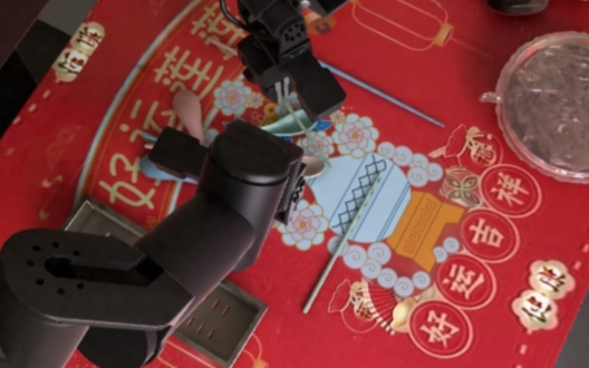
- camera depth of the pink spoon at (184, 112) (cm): 117.3
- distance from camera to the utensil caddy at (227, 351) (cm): 108.9
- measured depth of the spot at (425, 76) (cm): 122.4
